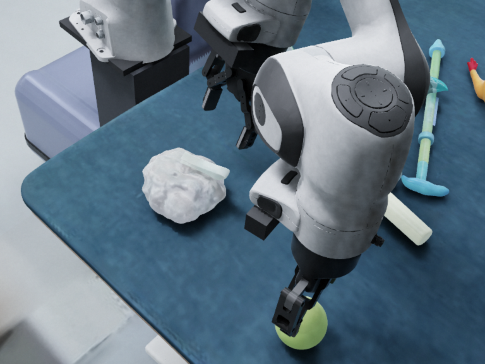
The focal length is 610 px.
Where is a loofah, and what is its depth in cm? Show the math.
Position in the image: (187, 194)
Edge pixels: (145, 167), (217, 203)
Size in the image = sqrt((217 - 145)^2 + (203 - 167)^2) = 80 px
Actual size ≈ 12.0 cm
Depth = focal length * actual size / size in the image = 610 * 12.0 / 80 = 91.5 cm
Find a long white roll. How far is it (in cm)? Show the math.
Position in the image: (398, 218)
Edge pixels: (397, 228), (412, 212)
Size in the image = sqrt((412 - 397)^2 + (228 - 212)^2) = 22 px
Actual size ≈ 3.2 cm
Depth = focal length * actual size / size in the image = 610 * 3.2 / 22 = 88.7 cm
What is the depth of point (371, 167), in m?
0.498
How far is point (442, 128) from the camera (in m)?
1.101
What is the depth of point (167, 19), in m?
1.144
